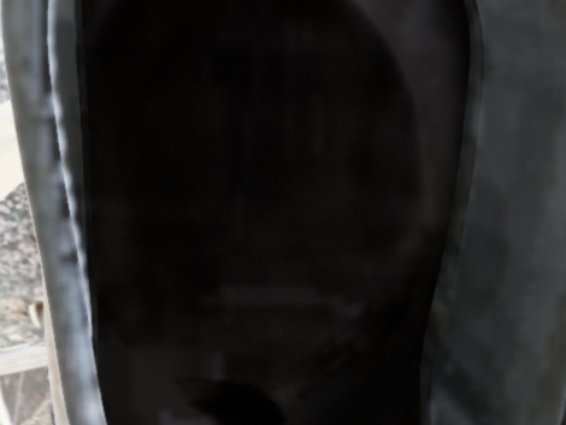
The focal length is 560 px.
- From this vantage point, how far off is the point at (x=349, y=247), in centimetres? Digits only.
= 11.3
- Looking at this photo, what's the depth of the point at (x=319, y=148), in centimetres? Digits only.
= 10.6
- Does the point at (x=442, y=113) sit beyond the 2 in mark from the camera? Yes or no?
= yes
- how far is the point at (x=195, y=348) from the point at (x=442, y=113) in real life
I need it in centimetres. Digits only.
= 7.2
